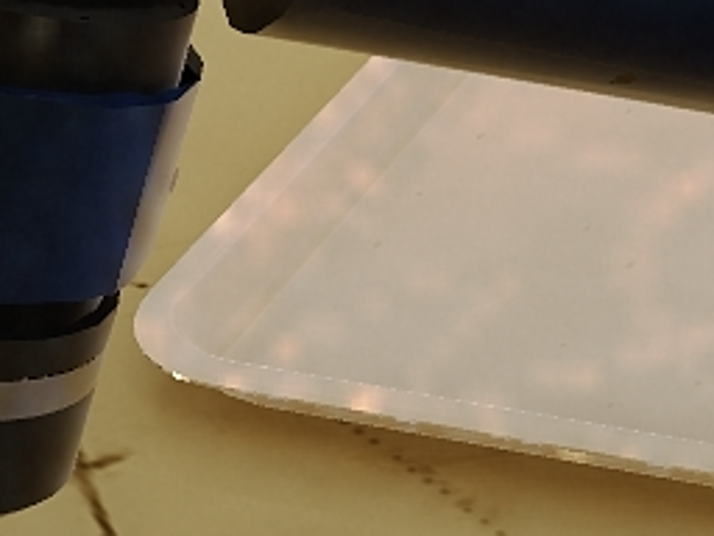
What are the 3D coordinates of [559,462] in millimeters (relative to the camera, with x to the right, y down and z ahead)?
(48, 46, 658)

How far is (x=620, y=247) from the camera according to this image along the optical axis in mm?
740

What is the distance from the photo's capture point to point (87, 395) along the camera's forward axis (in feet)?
1.315

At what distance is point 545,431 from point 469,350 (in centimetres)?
6.8

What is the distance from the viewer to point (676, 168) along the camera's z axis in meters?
0.776

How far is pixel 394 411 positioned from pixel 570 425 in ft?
0.137

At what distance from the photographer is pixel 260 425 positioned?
0.682m

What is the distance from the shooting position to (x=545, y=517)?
0.639m

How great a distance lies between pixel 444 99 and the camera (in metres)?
0.822

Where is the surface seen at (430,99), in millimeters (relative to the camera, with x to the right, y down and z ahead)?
(22, -49, 819)

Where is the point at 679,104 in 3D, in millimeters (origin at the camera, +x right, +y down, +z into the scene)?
(49, -25, 421)

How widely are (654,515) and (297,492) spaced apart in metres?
0.084

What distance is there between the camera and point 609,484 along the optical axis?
64.9cm

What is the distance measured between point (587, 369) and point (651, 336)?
0.022m

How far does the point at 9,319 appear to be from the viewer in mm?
380

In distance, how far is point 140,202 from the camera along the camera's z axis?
0.381 metres
